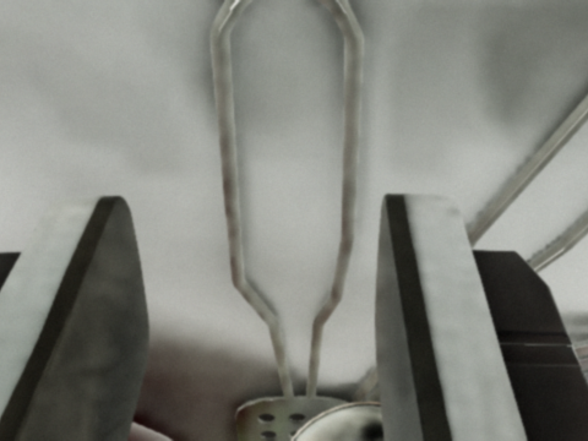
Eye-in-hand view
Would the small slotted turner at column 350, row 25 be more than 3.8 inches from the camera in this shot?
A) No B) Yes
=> A) No
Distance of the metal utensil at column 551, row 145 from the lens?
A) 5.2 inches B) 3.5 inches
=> B) 3.5 inches
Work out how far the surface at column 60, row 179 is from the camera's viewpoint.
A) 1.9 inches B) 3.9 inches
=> B) 3.9 inches
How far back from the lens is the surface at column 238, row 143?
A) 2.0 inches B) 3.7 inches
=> B) 3.7 inches
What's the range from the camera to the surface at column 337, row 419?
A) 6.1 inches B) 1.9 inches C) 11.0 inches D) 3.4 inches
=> A) 6.1 inches
